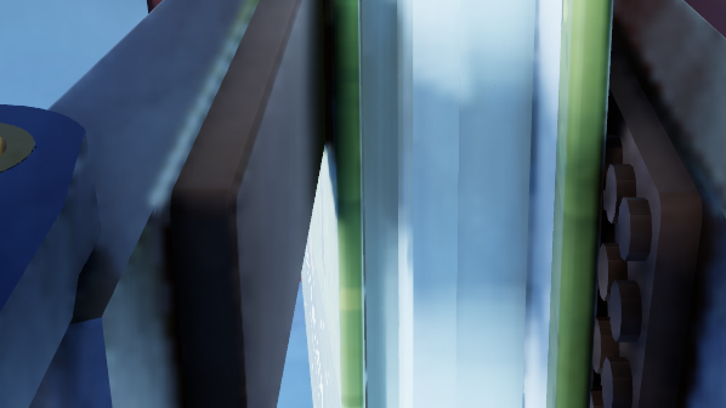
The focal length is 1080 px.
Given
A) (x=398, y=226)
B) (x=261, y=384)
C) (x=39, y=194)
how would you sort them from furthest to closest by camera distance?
(x=398, y=226) → (x=261, y=384) → (x=39, y=194)

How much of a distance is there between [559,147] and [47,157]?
30mm

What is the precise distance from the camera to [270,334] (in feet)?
0.211

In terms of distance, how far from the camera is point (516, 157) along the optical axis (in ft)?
0.240

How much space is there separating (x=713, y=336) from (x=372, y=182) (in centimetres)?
4.9

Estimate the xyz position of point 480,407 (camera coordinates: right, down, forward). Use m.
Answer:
(0.009, 0.015, 0.080)

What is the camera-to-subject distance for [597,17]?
0.181ft

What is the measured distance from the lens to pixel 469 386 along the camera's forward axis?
0.080 m

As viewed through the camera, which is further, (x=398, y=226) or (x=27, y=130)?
(x=398, y=226)

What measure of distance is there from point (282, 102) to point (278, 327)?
14mm

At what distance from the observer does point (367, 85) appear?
9.1 cm

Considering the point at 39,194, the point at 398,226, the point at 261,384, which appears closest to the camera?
the point at 39,194

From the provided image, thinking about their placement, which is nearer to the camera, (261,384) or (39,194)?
(39,194)

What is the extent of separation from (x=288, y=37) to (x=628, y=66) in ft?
0.074

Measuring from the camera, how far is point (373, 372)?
0.100 m

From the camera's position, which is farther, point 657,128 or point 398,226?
point 398,226

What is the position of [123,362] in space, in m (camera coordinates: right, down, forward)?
(-0.009, 0.006, 0.043)

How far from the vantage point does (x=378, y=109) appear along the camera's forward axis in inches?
3.61

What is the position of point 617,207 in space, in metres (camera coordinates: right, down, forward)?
(0.013, 0.000, 0.055)

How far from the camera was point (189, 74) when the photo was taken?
6.2cm

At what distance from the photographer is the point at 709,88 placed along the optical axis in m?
0.060

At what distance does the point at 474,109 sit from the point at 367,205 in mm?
24
